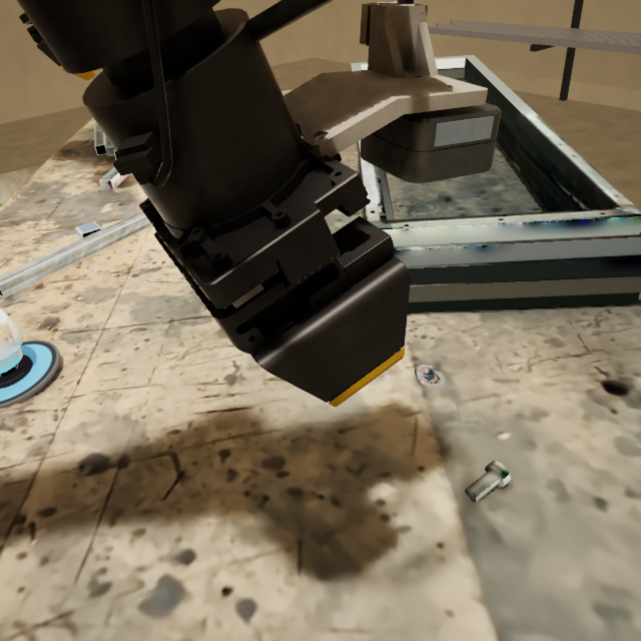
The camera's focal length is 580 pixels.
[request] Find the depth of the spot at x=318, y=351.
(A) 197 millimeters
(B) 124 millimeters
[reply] A
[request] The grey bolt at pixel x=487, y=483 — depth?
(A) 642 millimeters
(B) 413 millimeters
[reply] B
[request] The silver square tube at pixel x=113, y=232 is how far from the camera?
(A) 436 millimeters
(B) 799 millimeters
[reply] B
